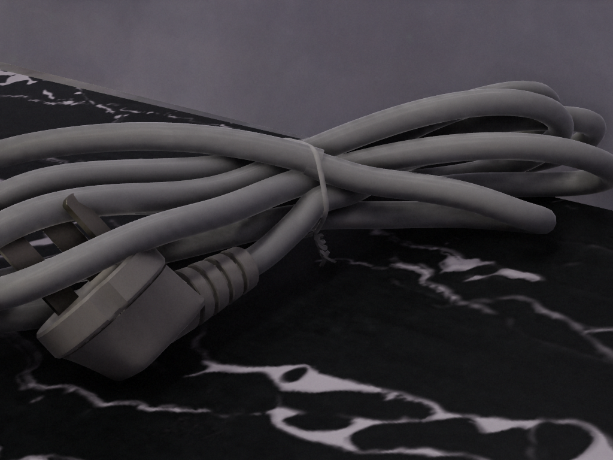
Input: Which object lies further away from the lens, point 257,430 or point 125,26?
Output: Point 125,26.
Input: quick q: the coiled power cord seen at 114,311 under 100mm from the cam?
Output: Nope.
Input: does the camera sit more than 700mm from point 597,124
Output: Nope.
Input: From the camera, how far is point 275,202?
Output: 302mm.
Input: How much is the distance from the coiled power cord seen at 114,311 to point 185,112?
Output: 184mm.
